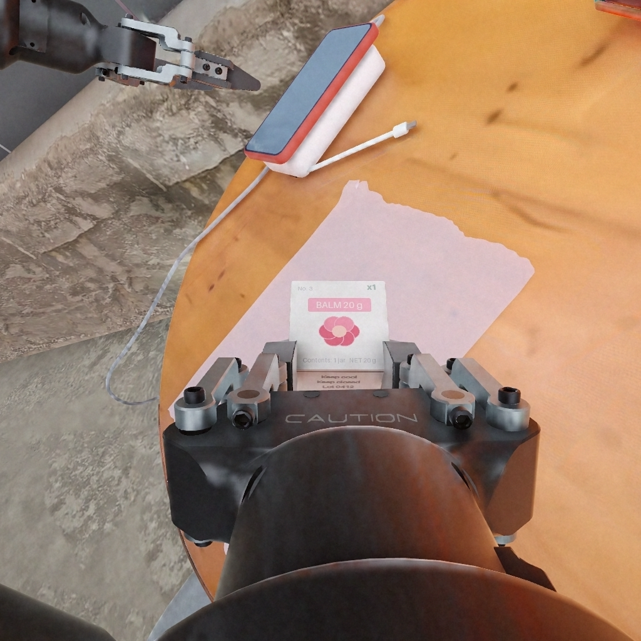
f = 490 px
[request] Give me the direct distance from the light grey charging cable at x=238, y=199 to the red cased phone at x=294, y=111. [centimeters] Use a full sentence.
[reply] The segment joining the light grey charging cable at x=238, y=199 and the red cased phone at x=294, y=111 has a length of 11.6 cm.
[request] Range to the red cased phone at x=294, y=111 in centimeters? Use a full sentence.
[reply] Seen from the camera, the red cased phone at x=294, y=111 lies at a depth of 48.4 cm.
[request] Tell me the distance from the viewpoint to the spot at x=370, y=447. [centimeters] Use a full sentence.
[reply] Seen from the camera, the spot at x=370, y=447 lies at a depth of 8.5 cm.
